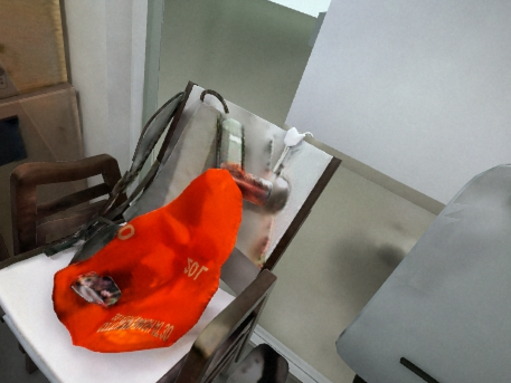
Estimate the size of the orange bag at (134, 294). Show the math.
Actual size ≈ 40.8 cm
Opposite edges: (71, 338), (241, 220)
Apparent size = √((241 − 71)² + (338 − 220)²) = 207 px
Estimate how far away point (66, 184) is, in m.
1.216
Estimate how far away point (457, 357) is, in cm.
60.7
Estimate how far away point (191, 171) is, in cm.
78.0
